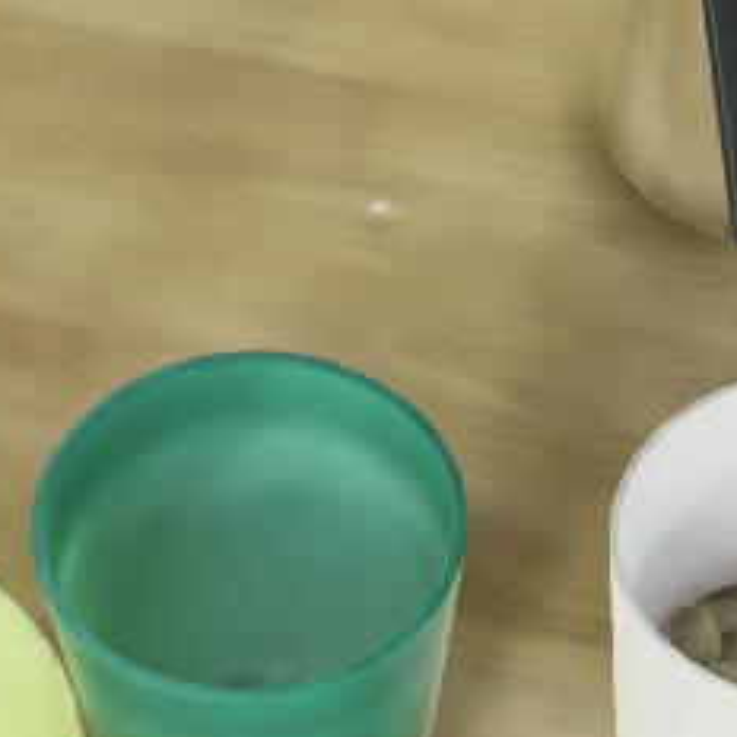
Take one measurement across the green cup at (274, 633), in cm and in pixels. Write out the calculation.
Physical size ≈ 7.0 cm
Opposite edges: (44, 592), (443, 664)
Size in pixels = √((443 - 44)² + (664 - 592)²) = 405 px
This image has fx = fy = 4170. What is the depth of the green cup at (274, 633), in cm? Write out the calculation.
Depth = focal length · physical size / size in pixels = 4170 · 7.0 / 405 = 72.1 cm
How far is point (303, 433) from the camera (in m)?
0.748
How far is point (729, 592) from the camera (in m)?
0.767
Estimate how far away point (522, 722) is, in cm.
79.3
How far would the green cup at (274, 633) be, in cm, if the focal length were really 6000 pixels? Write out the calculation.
Depth = focal length · physical size / size in pixels = 6000 · 7.0 / 405 = 103.7 cm
